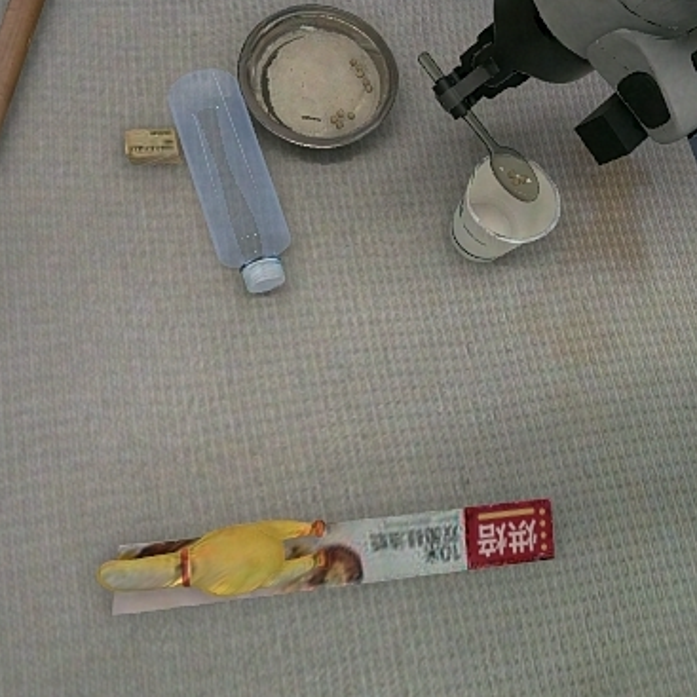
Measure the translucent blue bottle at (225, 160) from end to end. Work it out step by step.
Actual size ≈ 15.8 cm
Edges: (195, 71), (258, 259)
Apparent size = √((258 − 195)² + (259 − 71)²) = 198 px
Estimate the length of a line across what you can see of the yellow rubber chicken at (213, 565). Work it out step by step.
Actual size ≈ 4.0 cm
Edges: (206, 534), (221, 596)
Apparent size = √((221 − 206)² + (596 − 534)²) = 64 px
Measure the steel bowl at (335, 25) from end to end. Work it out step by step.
Actual size ≈ 13.2 cm
Edges: (246, 40), (389, 111)
Apparent size = √((389 − 246)² + (111 − 40)²) = 160 px
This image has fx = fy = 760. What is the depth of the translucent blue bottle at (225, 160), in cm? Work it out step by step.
Distance from the camera = focal length × actual size / apparent size = 760 × 15.8 / 198 = 60.6 cm
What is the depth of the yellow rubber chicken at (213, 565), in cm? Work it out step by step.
Distance from the camera = focal length × actual size / apparent size = 760 × 4.0 / 64 = 47.5 cm
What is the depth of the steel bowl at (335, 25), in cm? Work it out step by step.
Distance from the camera = focal length × actual size / apparent size = 760 × 13.2 / 160 = 62.7 cm
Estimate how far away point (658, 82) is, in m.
0.362
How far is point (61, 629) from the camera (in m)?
0.523
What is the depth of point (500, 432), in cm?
60.7
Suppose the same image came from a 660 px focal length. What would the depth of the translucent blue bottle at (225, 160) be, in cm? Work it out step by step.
Distance from the camera = focal length × actual size / apparent size = 660 × 15.8 / 198 = 52.7 cm
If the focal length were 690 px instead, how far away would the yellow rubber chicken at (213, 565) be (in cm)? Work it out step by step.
Distance from the camera = focal length × actual size / apparent size = 690 × 4.0 / 64 = 43.1 cm
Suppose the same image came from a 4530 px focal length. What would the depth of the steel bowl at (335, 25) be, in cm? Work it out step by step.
Distance from the camera = focal length × actual size / apparent size = 4530 × 13.2 / 160 = 373.7 cm
